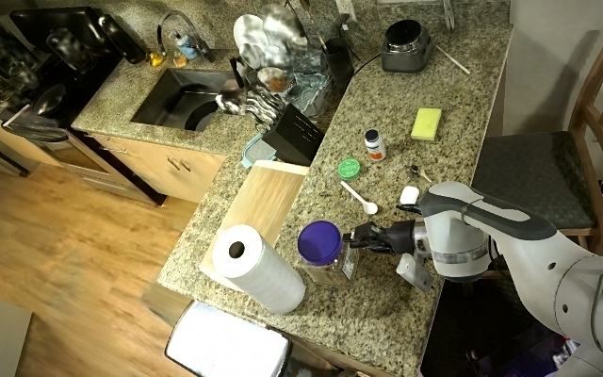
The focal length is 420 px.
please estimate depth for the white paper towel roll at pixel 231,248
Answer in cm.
99 centimeters

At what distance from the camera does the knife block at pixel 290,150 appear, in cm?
147 centimeters

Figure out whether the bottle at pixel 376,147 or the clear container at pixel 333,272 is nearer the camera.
the clear container

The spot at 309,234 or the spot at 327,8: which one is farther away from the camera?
the spot at 327,8

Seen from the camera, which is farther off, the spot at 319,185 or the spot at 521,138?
the spot at 521,138

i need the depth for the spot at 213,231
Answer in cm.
154 centimeters

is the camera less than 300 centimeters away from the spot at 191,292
yes

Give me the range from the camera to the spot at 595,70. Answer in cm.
132 centimeters

